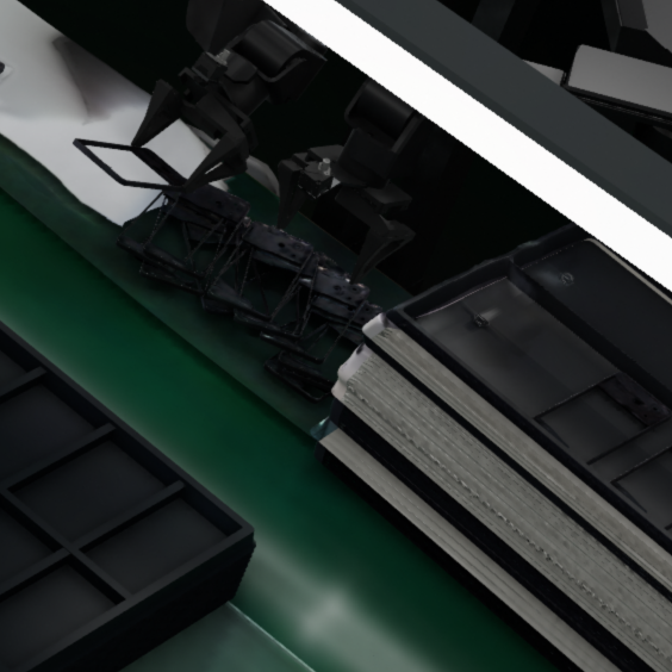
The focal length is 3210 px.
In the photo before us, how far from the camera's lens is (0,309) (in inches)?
138.89

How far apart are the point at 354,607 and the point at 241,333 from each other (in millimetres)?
414

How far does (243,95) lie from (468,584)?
587 mm

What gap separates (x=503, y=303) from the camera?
346.4cm

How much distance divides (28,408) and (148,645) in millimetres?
293

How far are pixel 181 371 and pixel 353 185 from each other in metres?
0.422

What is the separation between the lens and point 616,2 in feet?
11.077

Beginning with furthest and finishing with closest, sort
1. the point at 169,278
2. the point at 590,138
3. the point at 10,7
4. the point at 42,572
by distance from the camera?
the point at 10,7
the point at 169,278
the point at 42,572
the point at 590,138

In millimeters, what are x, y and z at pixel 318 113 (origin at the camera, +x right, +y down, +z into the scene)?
(-29, -371, 5355)

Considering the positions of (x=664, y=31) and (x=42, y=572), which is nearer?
(x=42, y=572)

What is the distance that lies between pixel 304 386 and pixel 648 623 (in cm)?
54.0

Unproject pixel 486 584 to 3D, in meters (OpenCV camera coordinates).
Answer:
(0.157, 0.259, 3.353)

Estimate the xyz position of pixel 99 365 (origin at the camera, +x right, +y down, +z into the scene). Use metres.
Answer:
(-0.259, 0.032, 3.509)

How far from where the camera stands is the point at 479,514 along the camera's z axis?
3.337 m

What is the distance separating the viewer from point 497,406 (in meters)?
3.306

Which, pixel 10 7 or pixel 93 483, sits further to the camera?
pixel 10 7

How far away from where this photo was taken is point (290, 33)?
3571 mm

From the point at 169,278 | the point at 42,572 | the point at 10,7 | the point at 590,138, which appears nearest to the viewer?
the point at 590,138

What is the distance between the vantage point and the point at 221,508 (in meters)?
3.232

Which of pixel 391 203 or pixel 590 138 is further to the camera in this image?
pixel 391 203

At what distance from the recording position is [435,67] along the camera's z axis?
182.6 cm

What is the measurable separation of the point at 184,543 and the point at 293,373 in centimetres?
40.5

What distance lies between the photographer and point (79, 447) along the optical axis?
10.629 feet
